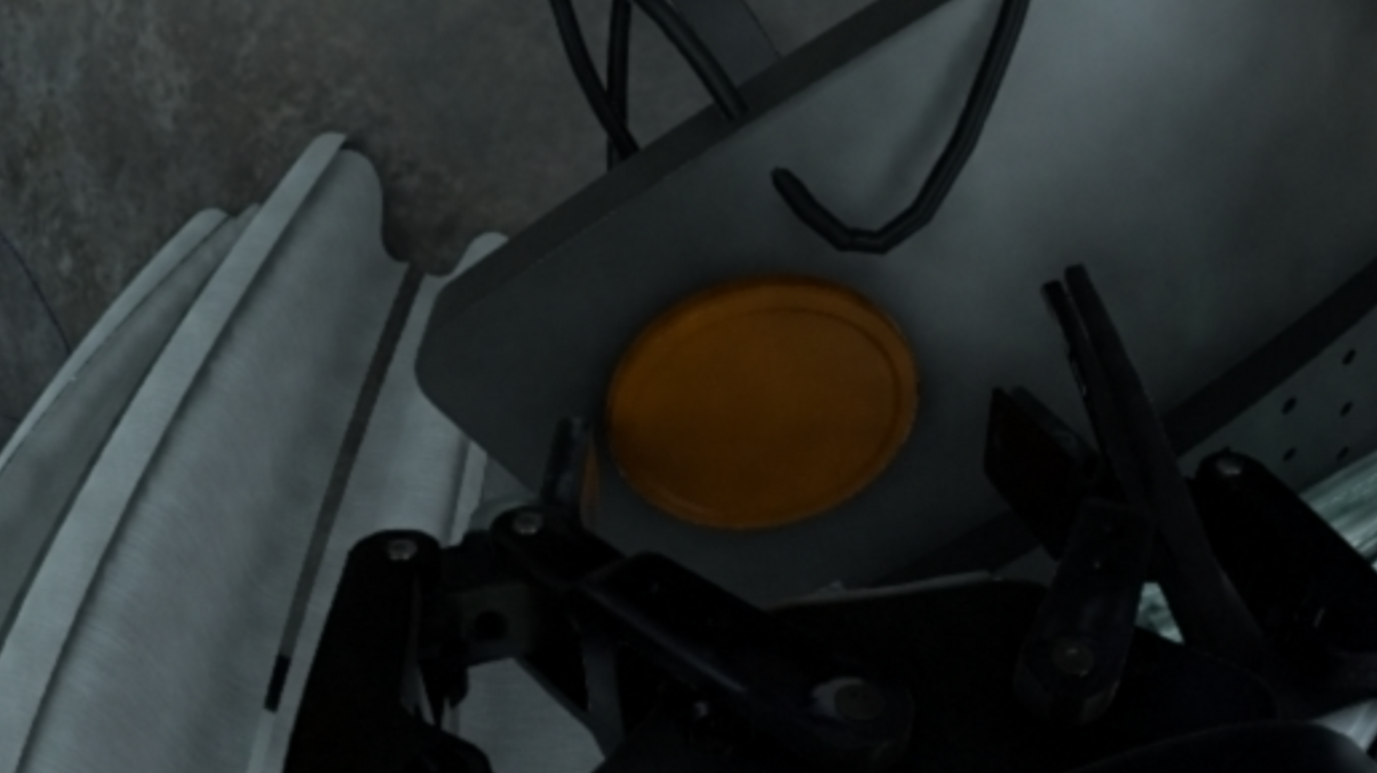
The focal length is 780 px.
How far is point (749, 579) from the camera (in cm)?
20.3
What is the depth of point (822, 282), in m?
0.150
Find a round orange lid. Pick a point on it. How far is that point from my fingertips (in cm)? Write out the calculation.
Where the fingertips would meet: pixel (786, 423), depth ~ 17.0 cm
Round orange lid: pixel (691, 418), depth ~ 16.2 cm
Ahead = object depth - fingertip depth = 16.2 - 17.0 = -0.8 cm
Right of the fingertips ~ -2.2 cm
Down from the fingertips ~ -0.3 cm
Straight-line distance = sqrt(ahead**2 + right**2 + down**2) = sqrt((-0.8)**2 + (-2.2)**2 + (-0.3)**2) = 2.4 cm
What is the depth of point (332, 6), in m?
0.883
